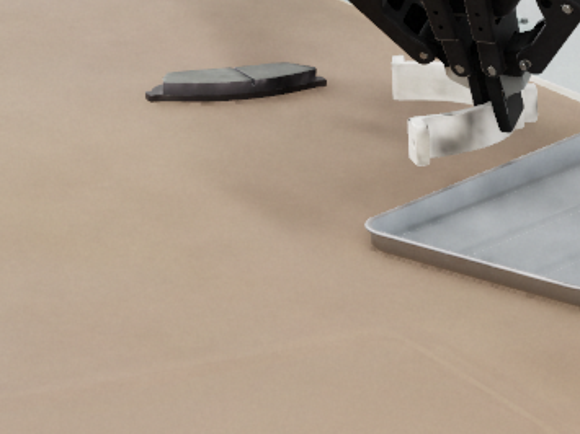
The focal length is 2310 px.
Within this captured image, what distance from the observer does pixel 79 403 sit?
0.954 meters

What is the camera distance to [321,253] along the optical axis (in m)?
1.144

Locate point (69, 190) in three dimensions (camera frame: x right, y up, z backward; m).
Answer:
(-0.117, 0.014, -1.233)

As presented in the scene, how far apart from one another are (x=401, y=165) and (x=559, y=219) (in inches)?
5.05

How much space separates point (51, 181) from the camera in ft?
4.087

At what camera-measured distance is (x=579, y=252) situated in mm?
1147

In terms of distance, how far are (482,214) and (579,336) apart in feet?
0.549

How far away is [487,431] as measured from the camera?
938mm

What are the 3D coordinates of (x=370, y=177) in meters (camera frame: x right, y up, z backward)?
(0.044, 0.022, -1.270)

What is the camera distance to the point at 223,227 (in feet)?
3.868

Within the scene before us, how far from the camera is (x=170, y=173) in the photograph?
1.266 m

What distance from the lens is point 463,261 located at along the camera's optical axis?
1.113m

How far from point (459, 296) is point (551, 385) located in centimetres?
11.4

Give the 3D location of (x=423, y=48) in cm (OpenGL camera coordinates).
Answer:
(6.6, 8.3, -114.0)

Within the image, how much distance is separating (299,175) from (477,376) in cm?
29.9

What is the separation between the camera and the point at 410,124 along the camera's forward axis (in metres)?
1.133

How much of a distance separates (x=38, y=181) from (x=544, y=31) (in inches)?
11.91

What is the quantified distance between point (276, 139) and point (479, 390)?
385 millimetres
